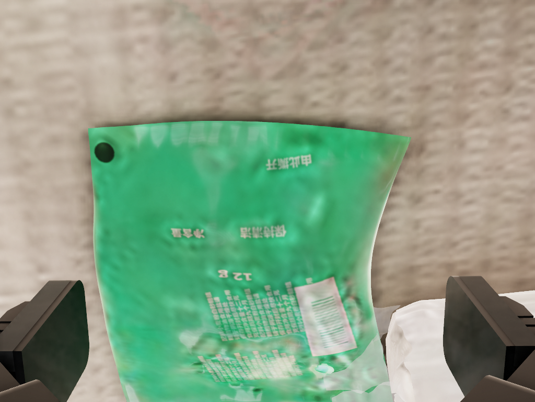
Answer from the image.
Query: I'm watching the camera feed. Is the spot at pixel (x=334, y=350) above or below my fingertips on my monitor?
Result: below
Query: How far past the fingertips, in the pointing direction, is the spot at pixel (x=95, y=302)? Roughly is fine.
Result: 4 centimetres
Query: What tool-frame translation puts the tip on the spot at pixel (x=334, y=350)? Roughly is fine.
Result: right 2 centimetres, down 2 centimetres, forward 2 centimetres
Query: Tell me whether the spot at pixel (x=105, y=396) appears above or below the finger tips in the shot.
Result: below
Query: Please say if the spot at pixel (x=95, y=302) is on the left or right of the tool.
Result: left
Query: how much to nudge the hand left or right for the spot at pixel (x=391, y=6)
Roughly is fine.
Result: right 3 centimetres
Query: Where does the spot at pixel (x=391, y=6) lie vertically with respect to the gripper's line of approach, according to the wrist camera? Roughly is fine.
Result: up 7 centimetres
